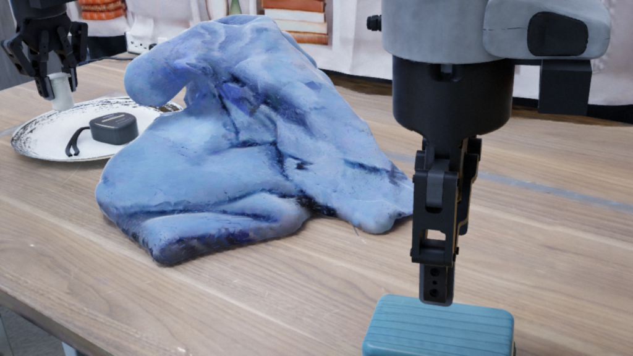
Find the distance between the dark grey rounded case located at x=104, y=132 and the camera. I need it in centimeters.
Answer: 98.6 cm
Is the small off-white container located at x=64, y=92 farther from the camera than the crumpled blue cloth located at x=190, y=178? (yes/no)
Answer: yes
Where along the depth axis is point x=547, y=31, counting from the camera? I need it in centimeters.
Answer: 36.0 cm
